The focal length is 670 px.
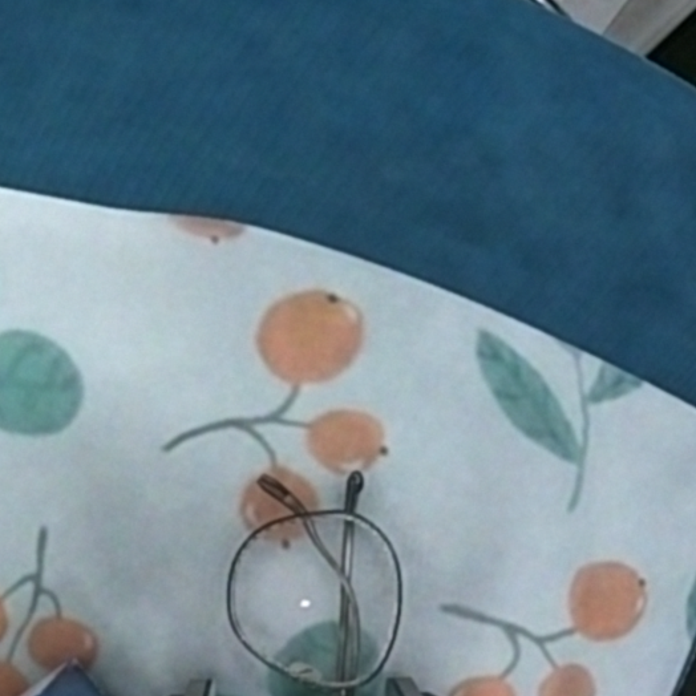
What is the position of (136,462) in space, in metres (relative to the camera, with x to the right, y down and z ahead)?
(-0.060, 0.031, 0.181)

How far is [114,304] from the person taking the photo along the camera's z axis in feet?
0.61

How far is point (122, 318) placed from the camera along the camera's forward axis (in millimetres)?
185

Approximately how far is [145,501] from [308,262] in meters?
0.08

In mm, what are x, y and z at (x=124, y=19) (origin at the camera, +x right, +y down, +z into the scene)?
(-68, -114, 201)

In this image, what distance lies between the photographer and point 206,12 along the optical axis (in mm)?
204

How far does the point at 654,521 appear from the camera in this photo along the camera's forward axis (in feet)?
0.65

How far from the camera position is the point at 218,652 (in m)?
0.18

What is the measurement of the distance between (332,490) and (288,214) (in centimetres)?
8.2

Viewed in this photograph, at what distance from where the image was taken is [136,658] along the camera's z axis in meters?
0.17

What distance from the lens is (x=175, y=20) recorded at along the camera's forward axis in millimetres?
202

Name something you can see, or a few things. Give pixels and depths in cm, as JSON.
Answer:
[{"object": "eyeglasses", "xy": [364, 586], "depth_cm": 16.7}]

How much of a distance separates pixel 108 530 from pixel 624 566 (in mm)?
160

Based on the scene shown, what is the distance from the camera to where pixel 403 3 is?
0.21 metres
